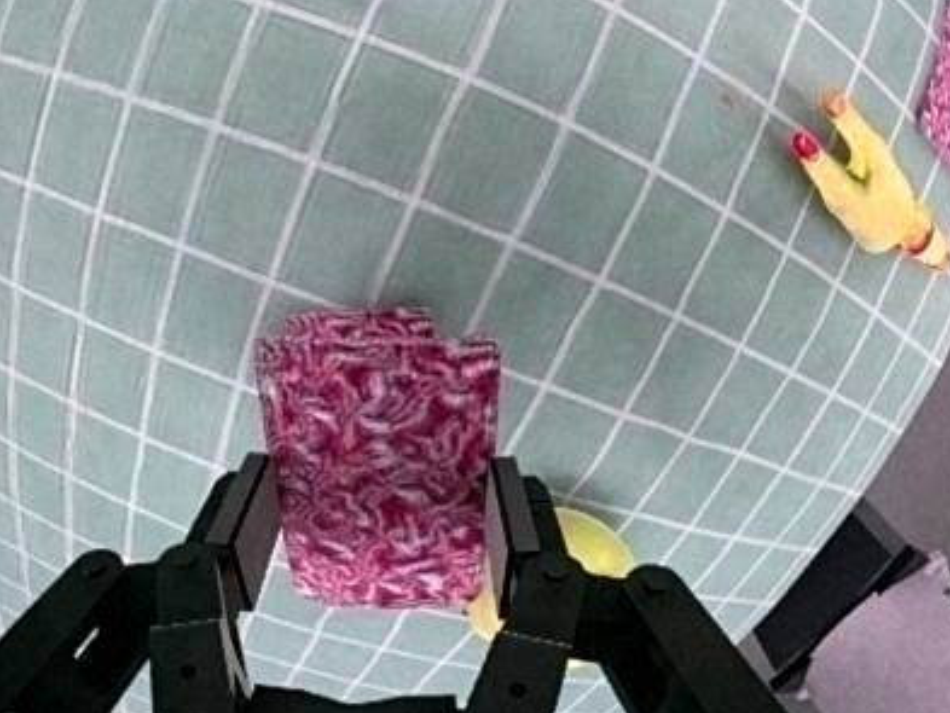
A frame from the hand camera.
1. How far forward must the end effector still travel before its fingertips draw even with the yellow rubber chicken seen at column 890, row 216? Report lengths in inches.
approx. 2.0 in
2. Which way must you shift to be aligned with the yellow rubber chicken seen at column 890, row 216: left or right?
right
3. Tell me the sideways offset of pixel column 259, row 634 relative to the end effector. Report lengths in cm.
left: 8.3 cm
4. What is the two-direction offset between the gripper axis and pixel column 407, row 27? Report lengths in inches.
right: 0.2 in and up: 4.9 in
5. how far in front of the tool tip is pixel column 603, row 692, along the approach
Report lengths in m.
approx. 0.081 m
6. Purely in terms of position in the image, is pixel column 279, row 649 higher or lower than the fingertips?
lower
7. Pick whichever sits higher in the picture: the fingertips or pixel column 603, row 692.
the fingertips
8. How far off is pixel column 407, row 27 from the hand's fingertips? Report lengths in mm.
approx. 145 mm
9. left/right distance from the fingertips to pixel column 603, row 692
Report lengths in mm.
right: 136 mm
